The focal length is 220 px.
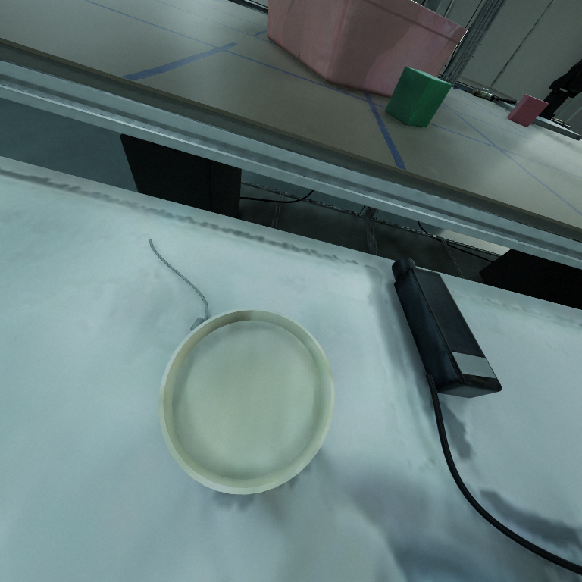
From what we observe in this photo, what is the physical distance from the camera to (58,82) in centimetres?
18.4

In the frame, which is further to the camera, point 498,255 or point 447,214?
point 498,255

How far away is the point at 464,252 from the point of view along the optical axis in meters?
1.58

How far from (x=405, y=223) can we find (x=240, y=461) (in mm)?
2157

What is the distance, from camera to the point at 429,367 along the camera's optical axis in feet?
0.56

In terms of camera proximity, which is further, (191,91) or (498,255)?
(498,255)

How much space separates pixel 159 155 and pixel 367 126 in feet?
2.13

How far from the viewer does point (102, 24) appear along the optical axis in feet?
0.82

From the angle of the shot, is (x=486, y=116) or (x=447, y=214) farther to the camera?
(x=486, y=116)

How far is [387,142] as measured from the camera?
0.24 meters

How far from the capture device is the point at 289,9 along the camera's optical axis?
0.39 m

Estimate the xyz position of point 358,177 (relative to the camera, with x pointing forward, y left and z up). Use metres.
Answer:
(0.217, -0.066, 0.112)

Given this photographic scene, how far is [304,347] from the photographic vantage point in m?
0.09

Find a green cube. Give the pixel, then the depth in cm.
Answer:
(430, 90), 28.5 cm

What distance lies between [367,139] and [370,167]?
0.160 ft

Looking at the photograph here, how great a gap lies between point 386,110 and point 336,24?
0.419 ft

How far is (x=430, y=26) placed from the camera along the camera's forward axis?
13.04 inches

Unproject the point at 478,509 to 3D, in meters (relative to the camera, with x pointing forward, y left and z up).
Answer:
(0.127, -0.108, -0.126)
